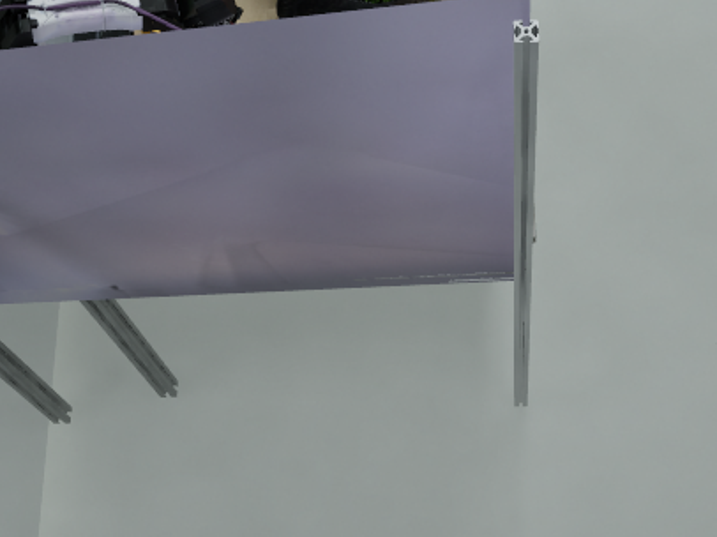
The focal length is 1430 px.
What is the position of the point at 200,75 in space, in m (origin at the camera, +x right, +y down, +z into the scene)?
(-0.209, -0.256, 1.908)

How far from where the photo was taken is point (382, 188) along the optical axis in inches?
88.68

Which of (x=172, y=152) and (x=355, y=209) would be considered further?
(x=355, y=209)

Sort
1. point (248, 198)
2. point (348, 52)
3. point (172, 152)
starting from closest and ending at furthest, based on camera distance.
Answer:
1. point (348, 52)
2. point (172, 152)
3. point (248, 198)

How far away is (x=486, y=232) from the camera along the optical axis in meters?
2.425

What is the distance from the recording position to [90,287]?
2.653 m

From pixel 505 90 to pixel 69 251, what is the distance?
35.58 inches

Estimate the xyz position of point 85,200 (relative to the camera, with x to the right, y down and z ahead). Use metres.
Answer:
(-0.429, -0.108, 2.287)

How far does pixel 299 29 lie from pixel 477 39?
0.229 meters

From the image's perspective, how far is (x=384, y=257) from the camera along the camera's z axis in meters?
2.527

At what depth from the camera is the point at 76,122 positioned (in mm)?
2035

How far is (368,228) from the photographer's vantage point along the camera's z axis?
240.6 cm

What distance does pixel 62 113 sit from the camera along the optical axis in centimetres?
200.9

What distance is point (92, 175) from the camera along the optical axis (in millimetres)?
2201

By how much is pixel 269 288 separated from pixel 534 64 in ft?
3.388

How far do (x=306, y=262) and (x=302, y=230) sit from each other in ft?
0.480

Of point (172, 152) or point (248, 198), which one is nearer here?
point (172, 152)

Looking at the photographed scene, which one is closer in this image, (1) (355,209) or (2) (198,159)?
(2) (198,159)

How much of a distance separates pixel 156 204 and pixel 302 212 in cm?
23.4

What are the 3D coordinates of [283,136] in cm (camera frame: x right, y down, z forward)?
(-10.9, -19.1, 208.1)

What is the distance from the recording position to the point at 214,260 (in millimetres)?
2535

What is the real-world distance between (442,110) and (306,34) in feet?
0.915

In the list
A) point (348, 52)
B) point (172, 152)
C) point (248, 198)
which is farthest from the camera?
point (248, 198)
